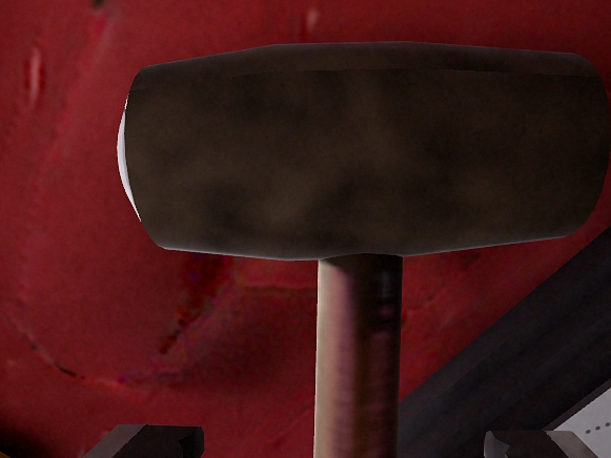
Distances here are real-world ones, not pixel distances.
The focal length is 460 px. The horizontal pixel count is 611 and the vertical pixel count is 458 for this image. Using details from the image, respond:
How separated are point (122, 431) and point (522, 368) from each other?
0.134 m

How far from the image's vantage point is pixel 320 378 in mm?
129

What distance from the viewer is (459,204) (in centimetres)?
10.6

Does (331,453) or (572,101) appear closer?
(572,101)

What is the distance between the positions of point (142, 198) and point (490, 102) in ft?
0.278

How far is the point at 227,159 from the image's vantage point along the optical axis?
10.5 cm

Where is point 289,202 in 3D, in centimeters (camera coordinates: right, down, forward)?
(-0.4, -0.6, 10.7)

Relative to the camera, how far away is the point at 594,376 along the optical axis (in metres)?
0.139

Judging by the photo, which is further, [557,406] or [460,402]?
[460,402]

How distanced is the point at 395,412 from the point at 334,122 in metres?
0.082

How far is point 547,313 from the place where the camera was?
0.160m

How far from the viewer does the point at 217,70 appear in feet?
0.367

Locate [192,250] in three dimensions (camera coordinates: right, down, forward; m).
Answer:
(-0.031, 0.006, 0.129)

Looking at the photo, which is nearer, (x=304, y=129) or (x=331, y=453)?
(x=304, y=129)

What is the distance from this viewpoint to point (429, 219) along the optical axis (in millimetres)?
109

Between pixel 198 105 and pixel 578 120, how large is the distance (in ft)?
0.290

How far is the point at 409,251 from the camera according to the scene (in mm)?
120
